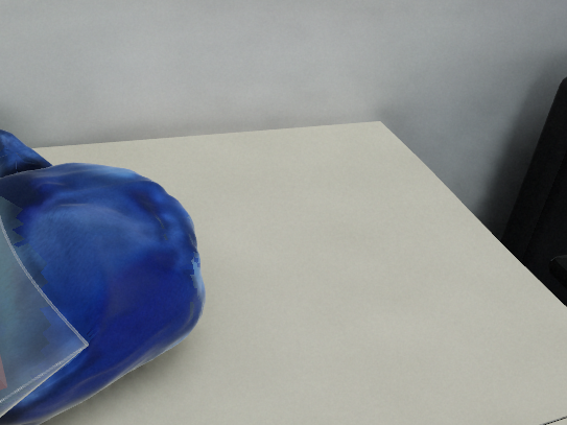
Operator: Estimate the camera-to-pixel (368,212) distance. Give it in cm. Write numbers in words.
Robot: Sixty-seven centimetres.
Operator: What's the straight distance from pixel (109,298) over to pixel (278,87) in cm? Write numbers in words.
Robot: Forty-one centimetres.
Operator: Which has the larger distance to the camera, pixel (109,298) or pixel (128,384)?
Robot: Pixel (128,384).
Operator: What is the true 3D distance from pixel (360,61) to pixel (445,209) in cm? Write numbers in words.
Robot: Nineteen centimetres.
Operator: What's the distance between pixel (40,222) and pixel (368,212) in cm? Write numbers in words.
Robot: Thirty-three centimetres.
